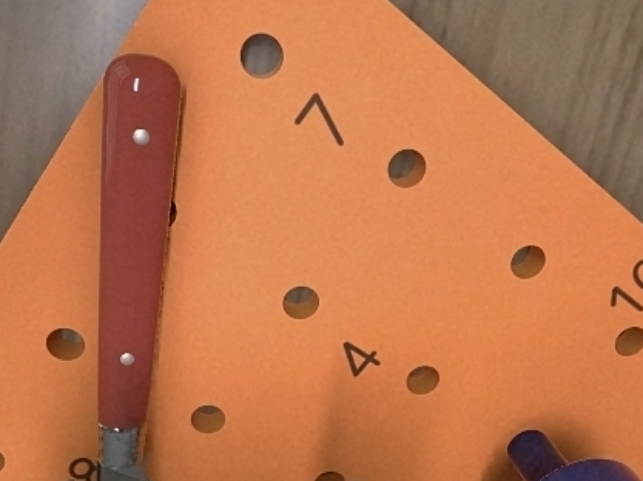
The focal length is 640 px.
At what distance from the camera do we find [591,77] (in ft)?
0.502

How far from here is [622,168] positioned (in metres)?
0.162

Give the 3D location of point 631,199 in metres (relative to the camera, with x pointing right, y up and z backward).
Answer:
(0.079, 0.010, -0.165)

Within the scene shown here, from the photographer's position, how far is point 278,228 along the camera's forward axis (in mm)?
144

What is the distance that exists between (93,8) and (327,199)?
0.205 feet

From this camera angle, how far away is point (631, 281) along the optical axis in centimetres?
16.1

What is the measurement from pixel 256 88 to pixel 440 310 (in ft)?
0.225

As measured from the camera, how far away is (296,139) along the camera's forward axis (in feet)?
0.453

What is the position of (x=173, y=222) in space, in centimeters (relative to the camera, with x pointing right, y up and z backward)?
(-3.3, 0.4, -14.0)

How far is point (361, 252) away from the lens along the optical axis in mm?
149

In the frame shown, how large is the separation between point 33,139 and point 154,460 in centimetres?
8.4

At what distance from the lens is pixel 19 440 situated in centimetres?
15.4

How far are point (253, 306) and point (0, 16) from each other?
0.264ft

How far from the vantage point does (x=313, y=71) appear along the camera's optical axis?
0.439ft

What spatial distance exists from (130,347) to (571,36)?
0.399 ft

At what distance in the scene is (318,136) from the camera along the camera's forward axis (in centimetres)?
13.8

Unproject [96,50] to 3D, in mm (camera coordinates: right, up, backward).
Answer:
(-47, 40, -136)
